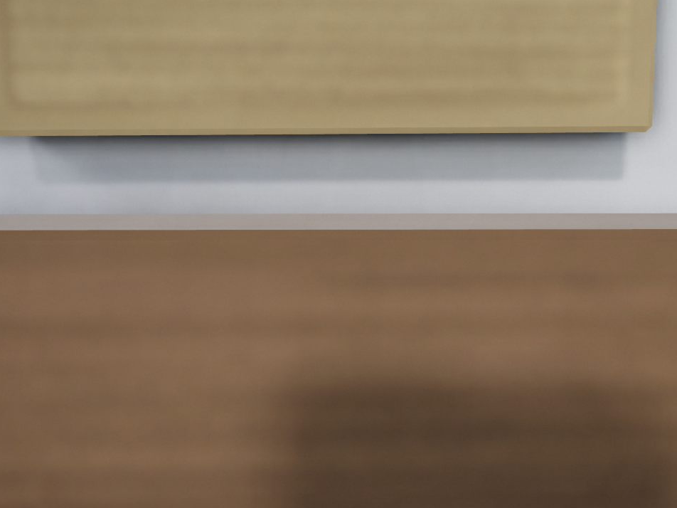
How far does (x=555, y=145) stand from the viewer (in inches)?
4.13

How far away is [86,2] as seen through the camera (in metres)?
0.089

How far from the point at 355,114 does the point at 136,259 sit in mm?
38

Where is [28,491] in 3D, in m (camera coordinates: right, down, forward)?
(-0.020, 0.016, 0.061)

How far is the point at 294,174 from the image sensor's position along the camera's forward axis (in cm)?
10.5

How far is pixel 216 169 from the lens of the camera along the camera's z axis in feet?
0.344

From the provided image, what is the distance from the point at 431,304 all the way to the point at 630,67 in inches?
1.73

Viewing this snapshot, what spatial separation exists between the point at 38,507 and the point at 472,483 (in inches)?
1.13

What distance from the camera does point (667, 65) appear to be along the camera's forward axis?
0.104 meters

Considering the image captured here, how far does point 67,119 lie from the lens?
0.091 meters

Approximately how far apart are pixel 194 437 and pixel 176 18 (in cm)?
4.6

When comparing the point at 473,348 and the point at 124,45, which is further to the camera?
the point at 124,45

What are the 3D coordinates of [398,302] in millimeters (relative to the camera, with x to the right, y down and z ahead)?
(4, 3, 60)

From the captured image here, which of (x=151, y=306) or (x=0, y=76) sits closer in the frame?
(x=151, y=306)

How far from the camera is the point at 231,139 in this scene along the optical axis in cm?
10.5

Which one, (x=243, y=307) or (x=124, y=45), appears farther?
(x=124, y=45)

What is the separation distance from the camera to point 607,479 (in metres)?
0.061

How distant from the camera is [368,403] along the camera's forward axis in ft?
0.198

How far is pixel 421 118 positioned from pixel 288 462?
1.65 inches

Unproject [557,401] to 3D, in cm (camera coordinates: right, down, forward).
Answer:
(1.4, 1.0, 6.0)
